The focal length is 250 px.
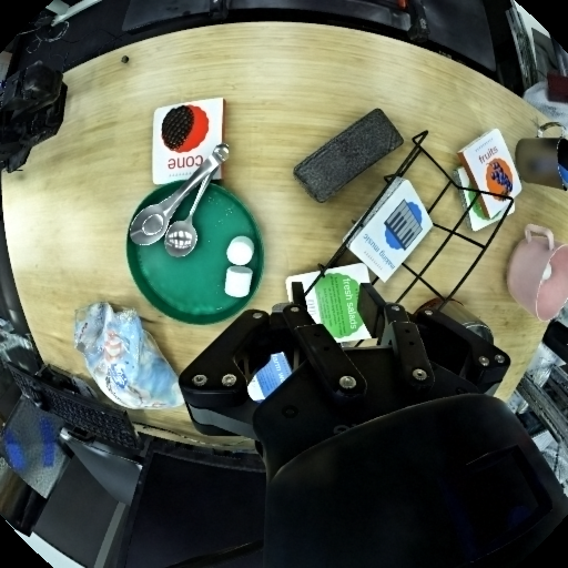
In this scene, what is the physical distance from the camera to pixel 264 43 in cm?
20.5

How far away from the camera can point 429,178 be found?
10.34 inches

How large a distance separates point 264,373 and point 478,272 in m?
0.355

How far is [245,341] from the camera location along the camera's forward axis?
10.0 centimetres

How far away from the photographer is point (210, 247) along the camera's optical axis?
0.299 m

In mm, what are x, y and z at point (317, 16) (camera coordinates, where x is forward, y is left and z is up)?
(203, -47, 370)

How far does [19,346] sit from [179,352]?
712mm

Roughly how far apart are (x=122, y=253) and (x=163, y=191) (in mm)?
117

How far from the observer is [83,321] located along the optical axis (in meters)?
0.294

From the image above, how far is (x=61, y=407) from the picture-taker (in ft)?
1.200

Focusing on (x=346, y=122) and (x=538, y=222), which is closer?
(x=346, y=122)

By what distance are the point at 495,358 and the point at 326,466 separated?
0.092 m

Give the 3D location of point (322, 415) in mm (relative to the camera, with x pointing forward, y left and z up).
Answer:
(66, -11, -38)

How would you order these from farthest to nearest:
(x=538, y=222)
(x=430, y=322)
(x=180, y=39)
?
(x=538, y=222)
(x=180, y=39)
(x=430, y=322)

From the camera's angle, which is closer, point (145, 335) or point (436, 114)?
point (436, 114)

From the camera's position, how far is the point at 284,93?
23.3cm

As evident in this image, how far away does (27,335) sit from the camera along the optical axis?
451mm
